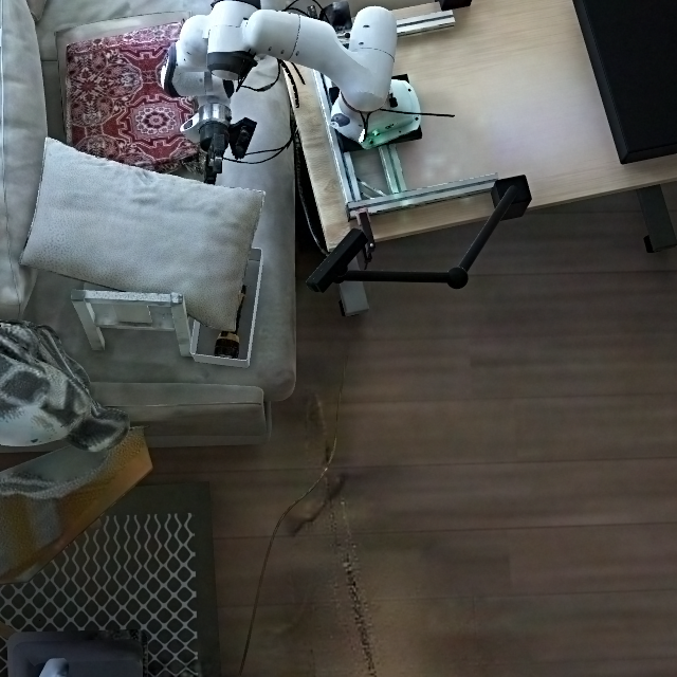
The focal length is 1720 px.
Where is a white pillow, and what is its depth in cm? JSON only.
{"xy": [154, 246], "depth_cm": 424.0}
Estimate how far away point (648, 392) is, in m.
5.05
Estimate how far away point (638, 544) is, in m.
4.93
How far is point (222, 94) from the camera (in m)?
4.40
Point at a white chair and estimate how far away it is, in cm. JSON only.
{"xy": [102, 299], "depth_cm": 407.6}
